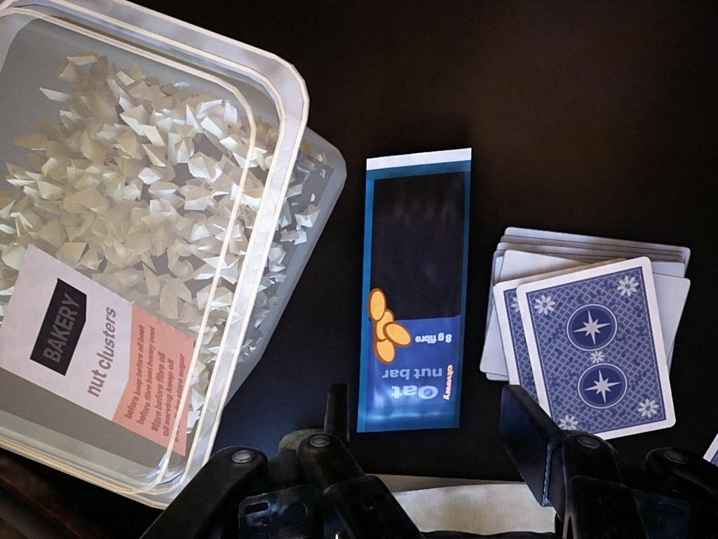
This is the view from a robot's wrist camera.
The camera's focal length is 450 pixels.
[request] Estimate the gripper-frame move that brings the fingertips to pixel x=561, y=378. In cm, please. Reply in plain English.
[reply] The TCP reaches pixel x=561, y=378 after a tool-frame translation of 7.8 cm to the right, 1.4 cm down and 5.5 cm forward.
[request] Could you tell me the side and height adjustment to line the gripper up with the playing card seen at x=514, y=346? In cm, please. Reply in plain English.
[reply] Shift 5.4 cm to the right and 0.1 cm up.
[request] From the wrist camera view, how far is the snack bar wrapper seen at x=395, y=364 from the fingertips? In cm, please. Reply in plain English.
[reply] About 5.5 cm.
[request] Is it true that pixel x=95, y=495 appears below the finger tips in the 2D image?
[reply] Yes.
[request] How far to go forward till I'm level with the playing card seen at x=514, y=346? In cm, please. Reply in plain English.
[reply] 5.8 cm along the approach axis.
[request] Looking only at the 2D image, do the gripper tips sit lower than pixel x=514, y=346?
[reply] Yes.
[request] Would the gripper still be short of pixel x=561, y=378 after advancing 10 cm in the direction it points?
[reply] no
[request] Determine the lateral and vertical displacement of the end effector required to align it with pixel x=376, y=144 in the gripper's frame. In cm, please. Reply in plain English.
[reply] 1.4 cm to the left and 9.9 cm up should do it.
